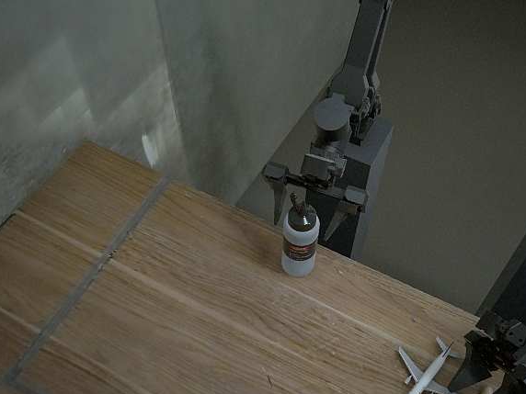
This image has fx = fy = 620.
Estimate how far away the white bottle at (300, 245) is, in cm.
107.6
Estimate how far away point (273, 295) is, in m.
1.128
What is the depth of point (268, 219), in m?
2.275
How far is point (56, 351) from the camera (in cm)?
106.0
